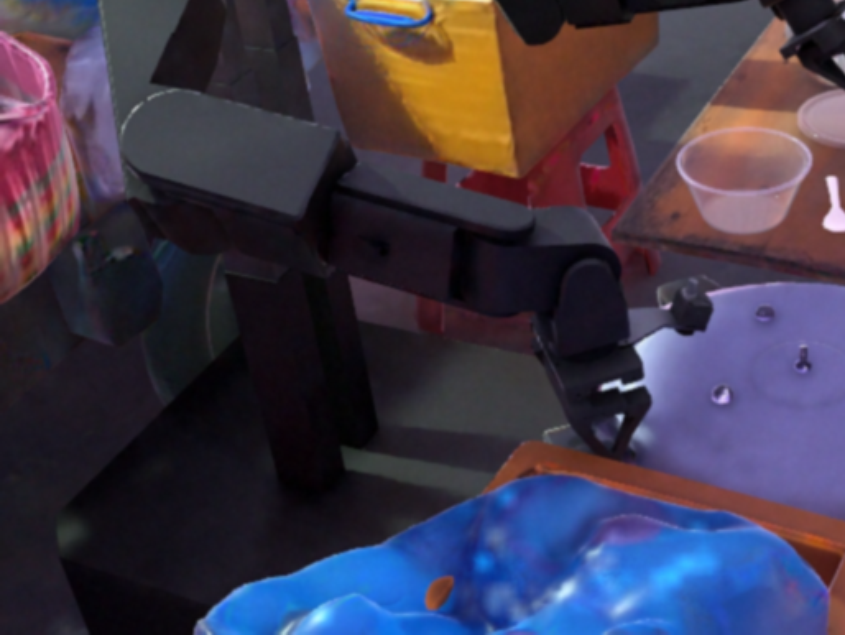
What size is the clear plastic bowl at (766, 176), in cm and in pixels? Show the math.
Real size ≈ 12.1 cm
Opposite edges: (683, 180), (803, 180)
Apparent size = 803 − 683 = 120 px
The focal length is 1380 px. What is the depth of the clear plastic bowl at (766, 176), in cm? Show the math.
Distance from the camera = focal length × real size ÷ apparent size = 1380 × 12.1 ÷ 120 = 139.2 cm
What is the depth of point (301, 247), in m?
1.027
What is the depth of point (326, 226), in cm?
103.6
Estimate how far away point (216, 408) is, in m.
2.077
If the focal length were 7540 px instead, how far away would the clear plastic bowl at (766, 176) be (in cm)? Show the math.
Distance from the camera = focal length × real size ÷ apparent size = 7540 × 12.1 ÷ 120 = 760.3 cm
